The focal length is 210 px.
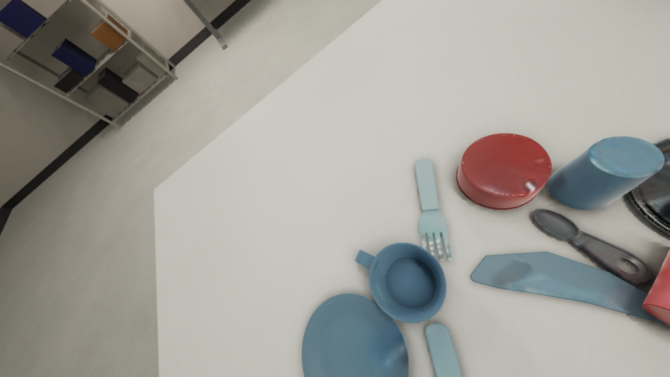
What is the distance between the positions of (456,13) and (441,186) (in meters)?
0.288

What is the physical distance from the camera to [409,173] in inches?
9.83

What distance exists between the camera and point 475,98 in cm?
25.6

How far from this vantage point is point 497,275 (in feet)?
0.592

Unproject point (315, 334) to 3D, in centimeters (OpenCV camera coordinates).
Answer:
(-2.0, 14.5, 21.3)

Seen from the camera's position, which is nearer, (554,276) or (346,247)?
(554,276)

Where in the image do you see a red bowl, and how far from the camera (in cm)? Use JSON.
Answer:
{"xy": [504, 180], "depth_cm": 18.3}

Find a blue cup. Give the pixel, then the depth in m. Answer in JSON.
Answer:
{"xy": [400, 265], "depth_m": 0.212}

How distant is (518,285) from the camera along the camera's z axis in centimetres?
17.3

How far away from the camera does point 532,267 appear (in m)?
0.174

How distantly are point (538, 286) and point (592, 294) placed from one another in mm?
30

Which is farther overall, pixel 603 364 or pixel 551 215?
pixel 551 215

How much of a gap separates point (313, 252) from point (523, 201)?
0.211 meters

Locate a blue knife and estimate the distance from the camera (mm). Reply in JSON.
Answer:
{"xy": [544, 281], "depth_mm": 168}

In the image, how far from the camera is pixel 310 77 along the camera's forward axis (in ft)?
1.317

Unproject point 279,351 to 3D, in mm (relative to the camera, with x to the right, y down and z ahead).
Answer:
(-59, 172, 226)

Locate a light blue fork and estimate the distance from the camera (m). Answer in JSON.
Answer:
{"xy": [436, 225], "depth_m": 0.214}

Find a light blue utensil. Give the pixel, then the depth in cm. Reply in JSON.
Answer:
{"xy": [433, 334], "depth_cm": 17.9}

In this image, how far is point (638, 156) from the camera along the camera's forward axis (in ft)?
0.454

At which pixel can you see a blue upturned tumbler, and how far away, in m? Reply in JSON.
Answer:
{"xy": [586, 190], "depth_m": 0.160}

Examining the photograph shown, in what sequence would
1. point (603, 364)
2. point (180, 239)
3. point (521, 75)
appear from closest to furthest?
point (603, 364) → point (521, 75) → point (180, 239)

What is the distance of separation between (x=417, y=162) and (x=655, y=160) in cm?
15.5

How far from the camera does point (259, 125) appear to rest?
401mm
